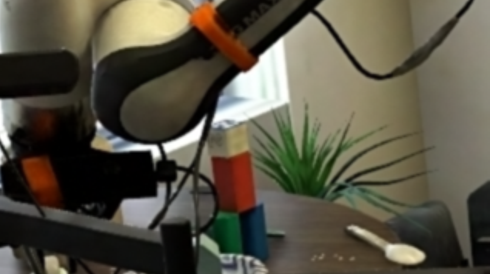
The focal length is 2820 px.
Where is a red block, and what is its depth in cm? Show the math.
Pixel: (242, 183)
Endpoints: (230, 157), (237, 213)
Size in the image = √((237 − 230)² + (213 − 157)²) = 56 px
Physical size ≈ 6.0 cm
Depth = focal length × physical size / size in the image = 2820 × 6.0 / 56 = 302.1 cm
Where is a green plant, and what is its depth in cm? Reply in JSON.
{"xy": [305, 183], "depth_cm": 400.2}
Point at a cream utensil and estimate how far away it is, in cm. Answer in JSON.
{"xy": [396, 253], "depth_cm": 288.1}
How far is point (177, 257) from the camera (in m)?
1.93
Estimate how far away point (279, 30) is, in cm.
241.4
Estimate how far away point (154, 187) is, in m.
2.53
